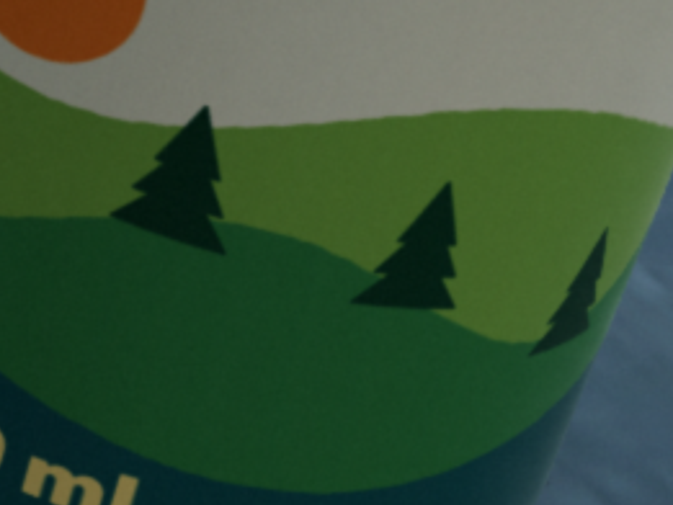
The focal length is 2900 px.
Q: Distance from the point at x=413, y=495 to the point at x=39, y=320 (meters)? Return JSON.
A: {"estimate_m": 0.030}
Q: Along the viewing direction, how far away is the point at x=14, y=390 (meters)? Return JSON.
A: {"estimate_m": 0.195}
Q: What depth does the camera see the point at x=671, y=106 at (meters)? Return JSON.
A: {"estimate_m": 0.198}
Q: Could you estimate how far the point at x=91, y=228 is from the camera (meters)? Return JSON.
A: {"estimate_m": 0.188}
Q: Could you estimate how far the point at x=359, y=341 is from the camera (meters)? Return JSON.
A: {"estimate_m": 0.192}
Q: Could you work out the distance between the point at x=359, y=341 and the point at x=14, y=390 (meters)? Return JSON.
A: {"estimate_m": 0.024}
Q: Depth reading at the point at x=39, y=320 (meters)? Return JSON.
A: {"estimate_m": 0.192}
